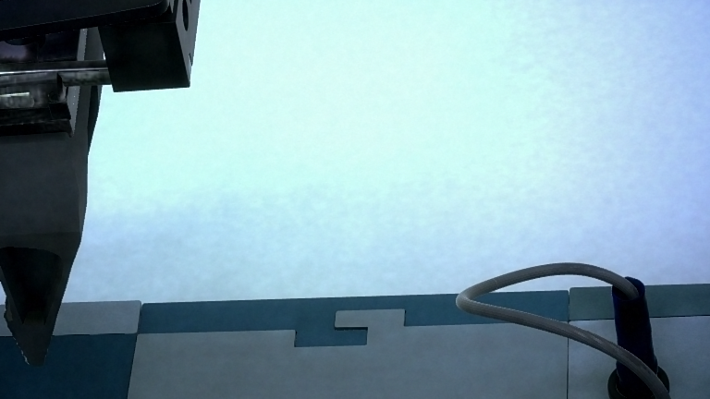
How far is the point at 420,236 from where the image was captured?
29.37 inches

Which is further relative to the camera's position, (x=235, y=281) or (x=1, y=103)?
(x=235, y=281)

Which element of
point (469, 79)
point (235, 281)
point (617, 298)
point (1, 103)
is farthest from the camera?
point (469, 79)

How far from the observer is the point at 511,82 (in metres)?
0.79

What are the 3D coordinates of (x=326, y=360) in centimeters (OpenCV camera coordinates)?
(-0.6, 3.7, 60.1)

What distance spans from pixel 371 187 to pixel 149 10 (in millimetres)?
286

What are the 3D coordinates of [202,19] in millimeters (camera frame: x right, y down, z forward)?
(-47, -56, 824)

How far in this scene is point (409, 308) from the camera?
2.002 feet

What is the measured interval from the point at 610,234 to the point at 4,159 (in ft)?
0.88

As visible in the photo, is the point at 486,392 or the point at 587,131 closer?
the point at 486,392

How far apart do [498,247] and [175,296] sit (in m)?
0.09

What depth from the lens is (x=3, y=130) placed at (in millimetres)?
508

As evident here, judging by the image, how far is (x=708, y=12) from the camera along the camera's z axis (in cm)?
79.9

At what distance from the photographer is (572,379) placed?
0.59 meters

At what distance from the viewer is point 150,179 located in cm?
77.6

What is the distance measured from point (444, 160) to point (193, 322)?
16.9 centimetres

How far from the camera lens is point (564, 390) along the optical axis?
0.59 metres
